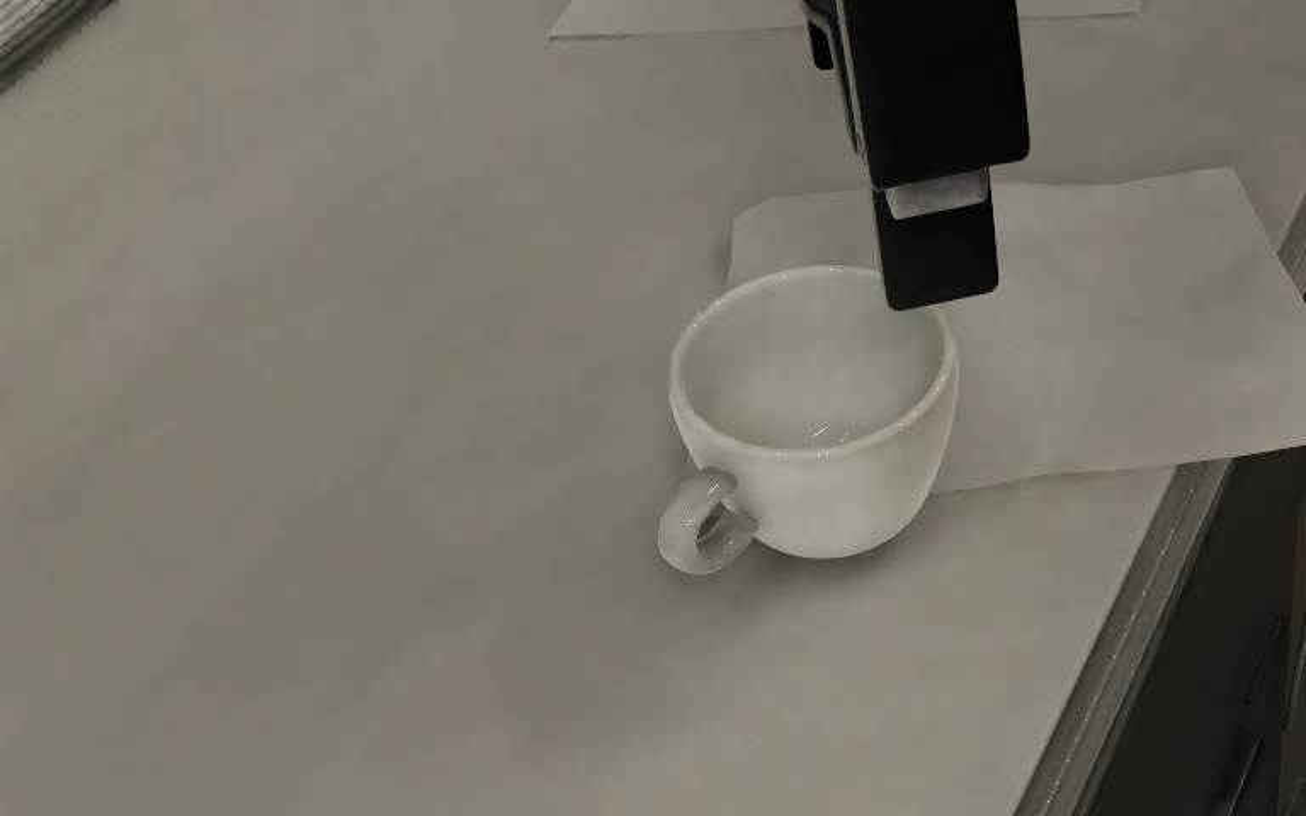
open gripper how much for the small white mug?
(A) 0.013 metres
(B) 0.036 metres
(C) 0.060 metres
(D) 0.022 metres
C

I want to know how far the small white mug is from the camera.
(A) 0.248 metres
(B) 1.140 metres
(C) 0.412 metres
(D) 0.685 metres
C

